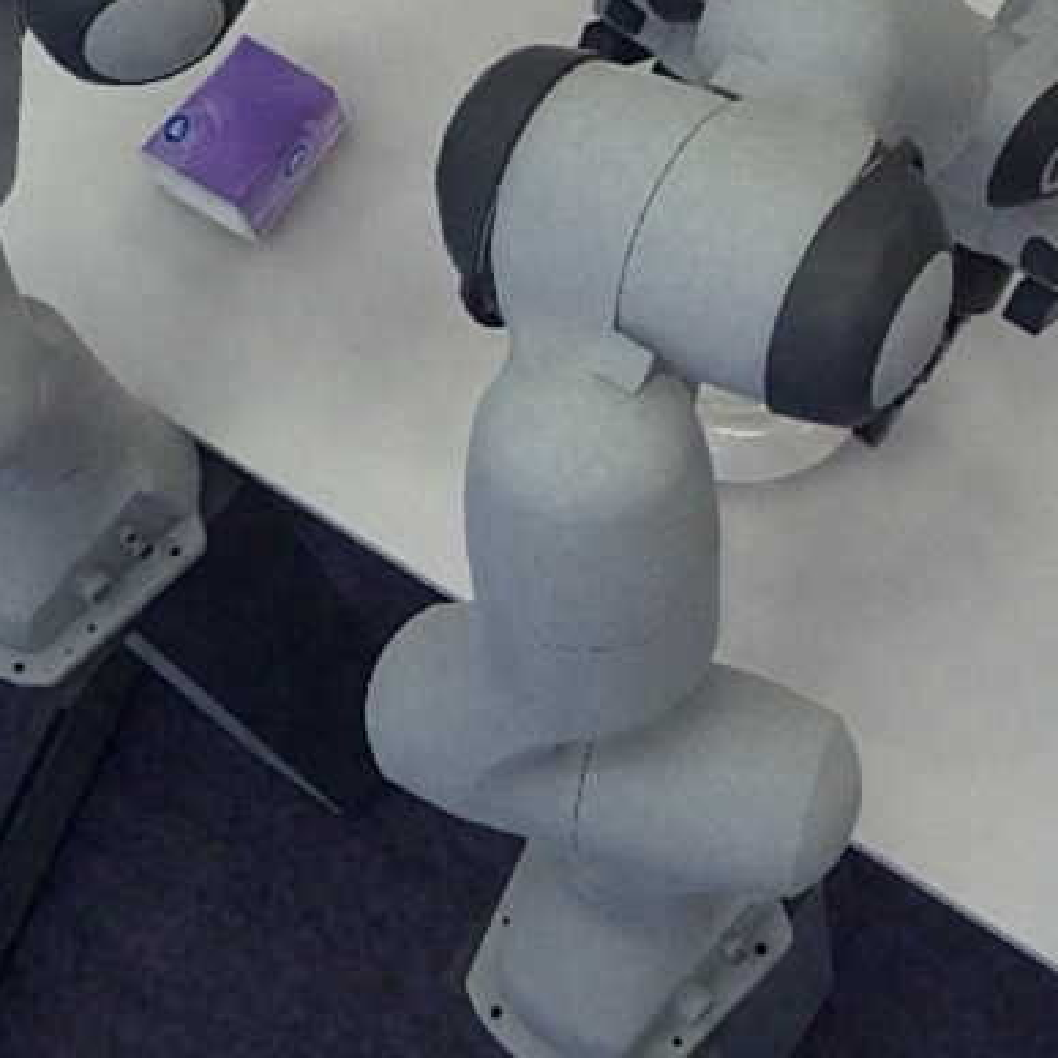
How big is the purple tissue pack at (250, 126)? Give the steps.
Physical size ≈ 13.3 cm
Endpoints: (191, 205), (298, 63)
Size in pixels = sqrt((298 - 191)^2 + (205 - 63)^2) = 178 px
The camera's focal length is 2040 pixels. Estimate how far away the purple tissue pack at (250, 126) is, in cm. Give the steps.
Distance from the camera = focal length * physical size / size in pixels = 2040 * 13.3 / 178 = 152.4 cm
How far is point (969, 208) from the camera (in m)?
1.24
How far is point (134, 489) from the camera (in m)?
1.39
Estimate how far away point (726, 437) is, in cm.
136.2
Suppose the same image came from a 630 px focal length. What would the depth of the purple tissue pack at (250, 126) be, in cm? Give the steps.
Distance from the camera = focal length * physical size / size in pixels = 630 * 13.3 / 178 = 47.1 cm
